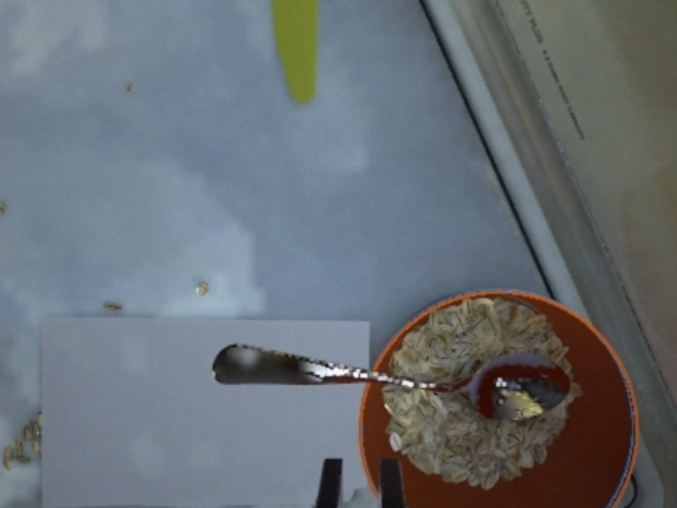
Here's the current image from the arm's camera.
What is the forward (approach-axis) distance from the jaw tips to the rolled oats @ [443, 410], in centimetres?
7.3 cm

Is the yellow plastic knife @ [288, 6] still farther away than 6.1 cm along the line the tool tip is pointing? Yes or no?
yes

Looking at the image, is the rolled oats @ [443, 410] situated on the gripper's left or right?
right

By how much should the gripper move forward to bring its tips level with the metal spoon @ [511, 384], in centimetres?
7.7 cm

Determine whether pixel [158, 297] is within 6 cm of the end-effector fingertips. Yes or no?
no

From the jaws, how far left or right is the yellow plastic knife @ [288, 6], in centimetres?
left: 3.9 cm

